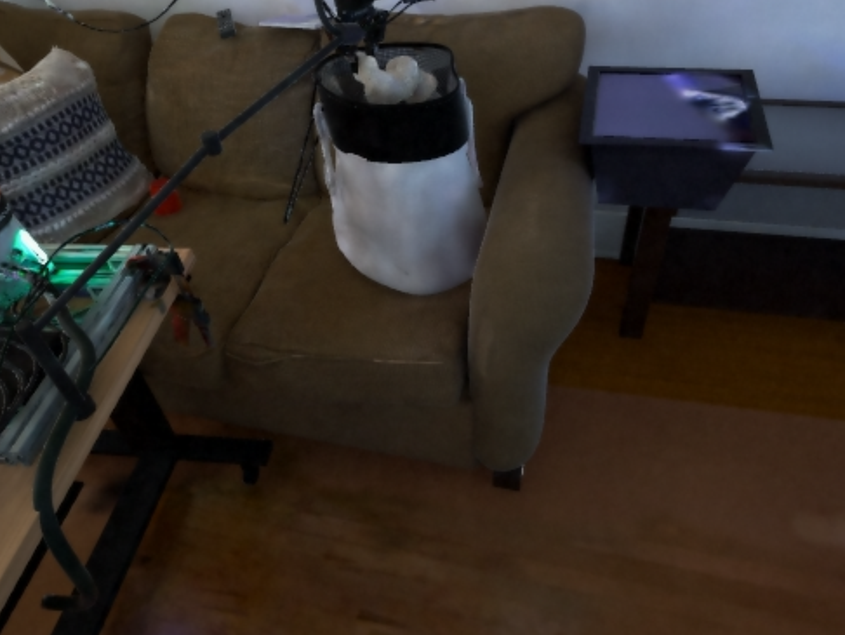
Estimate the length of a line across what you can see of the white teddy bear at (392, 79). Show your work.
Physical size: about 17.2 cm
Endpoints: (354, 77), (436, 83)
Size in the image = sqrt((436 - 354)^2 + (83 - 77)^2) = 82 px
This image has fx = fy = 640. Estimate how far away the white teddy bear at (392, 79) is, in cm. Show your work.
Depth = focal length * physical size / size in the image = 640 * 17.2 / 82 = 134.2 cm
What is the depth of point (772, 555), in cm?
147.7
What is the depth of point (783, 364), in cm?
187.6
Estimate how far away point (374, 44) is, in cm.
127.8
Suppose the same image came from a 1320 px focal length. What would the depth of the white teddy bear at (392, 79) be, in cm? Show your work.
Depth = focal length * physical size / size in the image = 1320 * 17.2 / 82 = 276.9 cm
